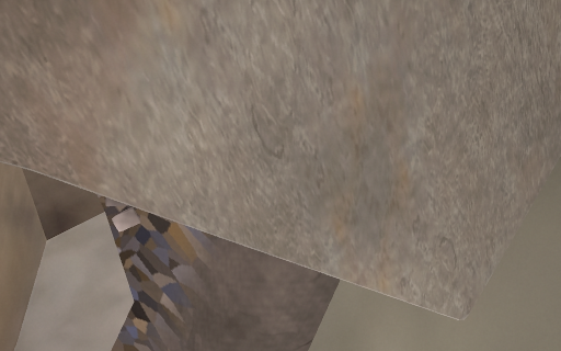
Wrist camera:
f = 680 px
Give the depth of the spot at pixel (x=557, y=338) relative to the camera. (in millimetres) ~1317 millimetres
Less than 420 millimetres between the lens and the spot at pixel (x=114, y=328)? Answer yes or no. no
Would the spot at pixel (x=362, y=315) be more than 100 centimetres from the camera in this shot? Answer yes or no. yes
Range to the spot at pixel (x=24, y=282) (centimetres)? ~52.9 centimetres
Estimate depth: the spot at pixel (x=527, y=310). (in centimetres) ~137.8 centimetres
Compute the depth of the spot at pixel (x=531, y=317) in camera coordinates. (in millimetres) ~1368 millimetres
